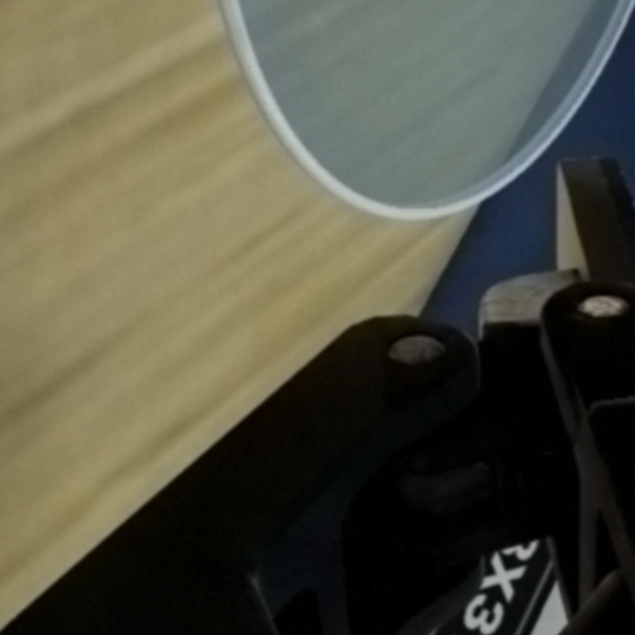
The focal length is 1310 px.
I need to know which is nearer the camera, the glass turntable plate located at (416, 25) or pixel (8, 345). Return JSON.
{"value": "pixel (8, 345)"}
Say which is more distant from the camera: pixel (373, 546) or pixel (386, 239). Return JSON.
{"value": "pixel (386, 239)"}
the depth at pixel (349, 455)? Report lengths in centimeters. Return JSON.
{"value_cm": 11}
How far back from the lens is pixel (239, 133)? Report lengths in centimeters. Return JSON.
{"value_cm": 34}
Can you tell me whether pixel (233, 310) or pixel (499, 229) is closer to the camera? Return JSON.
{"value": "pixel (233, 310)"}
Quick check: how far is the glass turntable plate located at (416, 25) from pixel (373, 546)? Report lengths in centimeters. Return JSON.
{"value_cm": 25}
